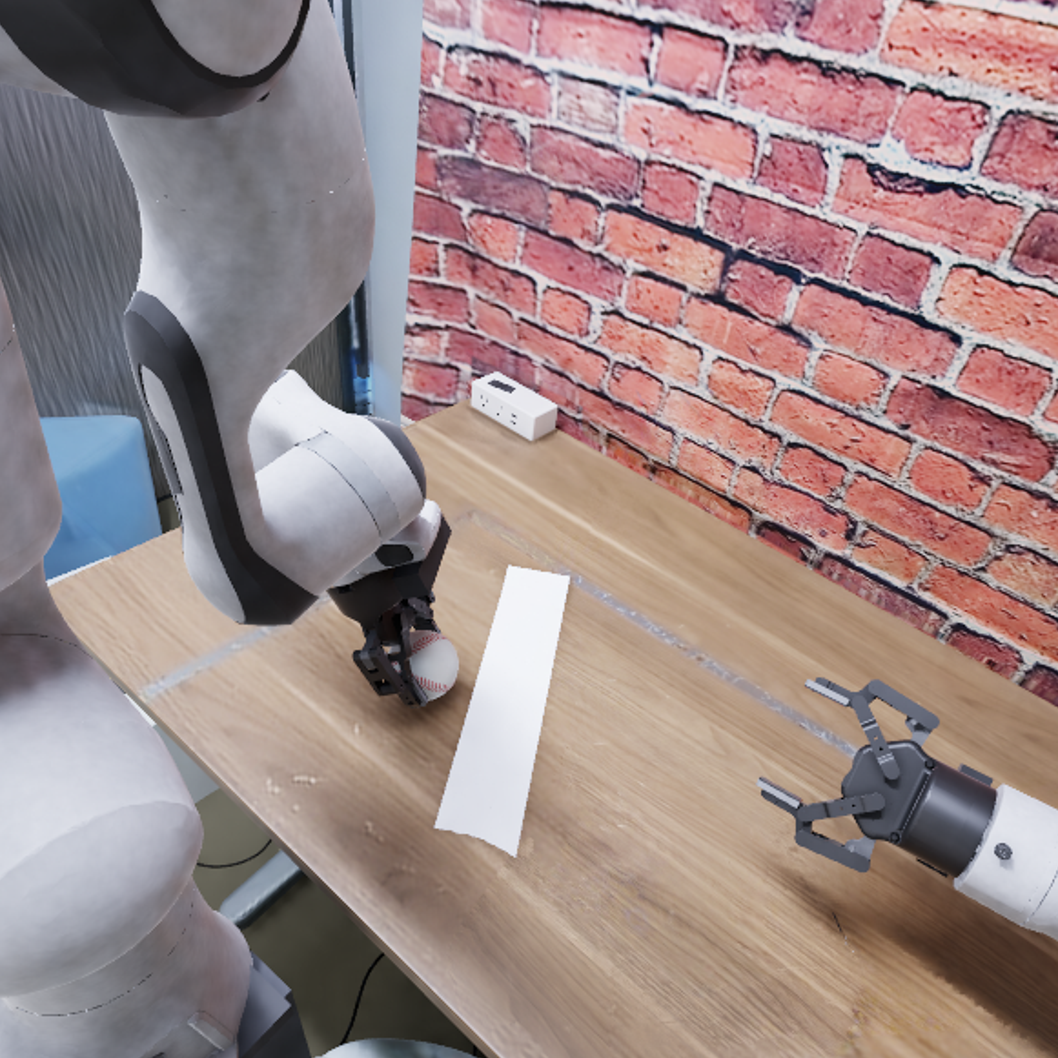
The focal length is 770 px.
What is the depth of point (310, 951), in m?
1.419
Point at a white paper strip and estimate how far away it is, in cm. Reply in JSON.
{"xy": [538, 607], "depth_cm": 94.8}
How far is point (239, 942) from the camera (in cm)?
59.3
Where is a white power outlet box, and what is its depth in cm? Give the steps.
Position in the image: (539, 417)
Edge pixels: (473, 381), (555, 429)
Apparent span = √((555 − 473)² + (429 − 381)²) = 95 px
True span ≈ 15.3 cm
Distance from the camera = focal length × true span / apparent span = 770 × 15.3 / 95 = 124.0 cm
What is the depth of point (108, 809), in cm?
29.1
